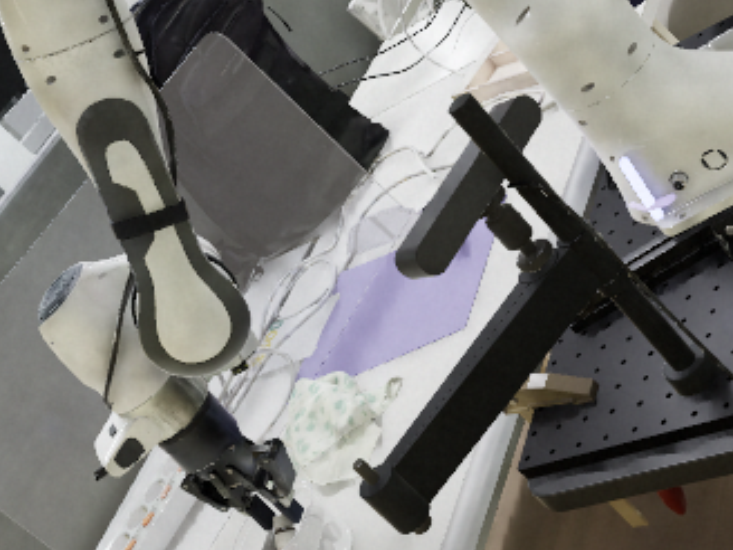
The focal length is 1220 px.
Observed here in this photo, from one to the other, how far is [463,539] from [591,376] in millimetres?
199

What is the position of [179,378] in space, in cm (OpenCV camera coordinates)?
(-18.1, 10.1, 118.2)

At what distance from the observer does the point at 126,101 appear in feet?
3.40

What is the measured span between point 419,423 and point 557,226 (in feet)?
0.62

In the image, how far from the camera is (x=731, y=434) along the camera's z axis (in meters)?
1.00

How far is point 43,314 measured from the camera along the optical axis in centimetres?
113.6

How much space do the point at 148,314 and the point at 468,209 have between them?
309 millimetres

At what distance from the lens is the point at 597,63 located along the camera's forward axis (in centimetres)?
109.8

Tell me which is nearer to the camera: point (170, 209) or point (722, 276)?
point (170, 209)

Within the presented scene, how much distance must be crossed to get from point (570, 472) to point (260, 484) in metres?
0.33

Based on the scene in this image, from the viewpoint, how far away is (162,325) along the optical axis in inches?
41.90

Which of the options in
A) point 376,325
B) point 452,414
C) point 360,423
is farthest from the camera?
point 376,325

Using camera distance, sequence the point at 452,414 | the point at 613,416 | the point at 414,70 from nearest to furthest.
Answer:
the point at 452,414, the point at 613,416, the point at 414,70

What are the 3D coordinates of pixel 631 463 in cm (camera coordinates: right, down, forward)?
(22.8, 16.3, 106.2)

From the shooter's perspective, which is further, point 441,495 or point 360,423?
point 360,423

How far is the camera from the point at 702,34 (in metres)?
1.49

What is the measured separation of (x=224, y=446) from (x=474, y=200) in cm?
42.2

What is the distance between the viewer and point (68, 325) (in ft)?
3.69

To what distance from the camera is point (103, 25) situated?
1.04 meters

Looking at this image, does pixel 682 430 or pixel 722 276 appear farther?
pixel 722 276

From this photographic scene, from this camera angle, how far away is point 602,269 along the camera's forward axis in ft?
3.23

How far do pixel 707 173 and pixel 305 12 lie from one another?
1.50m

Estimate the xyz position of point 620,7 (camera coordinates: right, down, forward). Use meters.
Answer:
(0.228, -0.240, 1.099)
